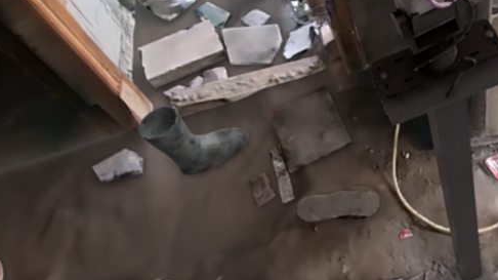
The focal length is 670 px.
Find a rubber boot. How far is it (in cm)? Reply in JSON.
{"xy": [192, 148], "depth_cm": 229.8}
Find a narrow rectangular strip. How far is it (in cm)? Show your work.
Location: (285, 189)
Endpoints: (274, 148), (289, 200)
Apparent size = √((289 − 274)² + (200 − 148)²) = 54 px
Physical size ≈ 19.7 cm
Depth = focal length × physical size / apparent size = 670 × 19.7 / 54 = 244.4 cm
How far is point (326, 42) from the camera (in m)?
2.35
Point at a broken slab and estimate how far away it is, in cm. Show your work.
Location: (268, 44)
Endpoints: (226, 47), (282, 43)
Apparent size = √((282 − 226)² + (47 − 43)²) = 56 px
Physical size ≈ 22.6 cm
Depth = focal length × physical size / apparent size = 670 × 22.6 / 56 = 270.4 cm
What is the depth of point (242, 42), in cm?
265.3
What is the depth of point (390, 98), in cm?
107.4
